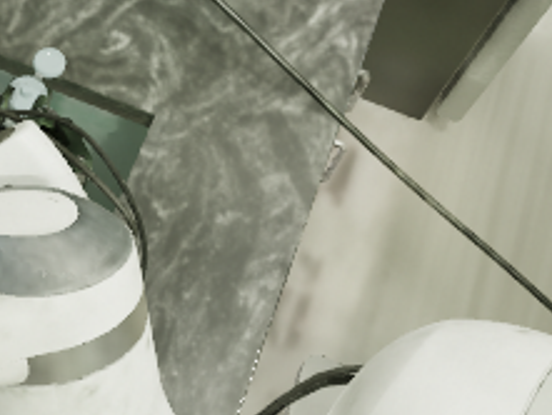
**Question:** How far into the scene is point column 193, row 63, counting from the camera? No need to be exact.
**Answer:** ~114 cm.

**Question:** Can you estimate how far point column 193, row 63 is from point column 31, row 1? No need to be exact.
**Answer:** ~18 cm.

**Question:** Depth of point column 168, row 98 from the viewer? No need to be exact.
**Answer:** ~112 cm.

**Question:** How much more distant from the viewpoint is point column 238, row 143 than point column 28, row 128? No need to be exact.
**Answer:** ~52 cm.

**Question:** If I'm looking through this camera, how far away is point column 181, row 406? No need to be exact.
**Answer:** ~101 cm.

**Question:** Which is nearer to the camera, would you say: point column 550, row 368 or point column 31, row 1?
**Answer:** Point column 550, row 368.

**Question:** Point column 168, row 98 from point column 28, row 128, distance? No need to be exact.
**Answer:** ~52 cm.

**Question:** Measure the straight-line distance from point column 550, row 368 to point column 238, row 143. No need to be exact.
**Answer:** ~74 cm.

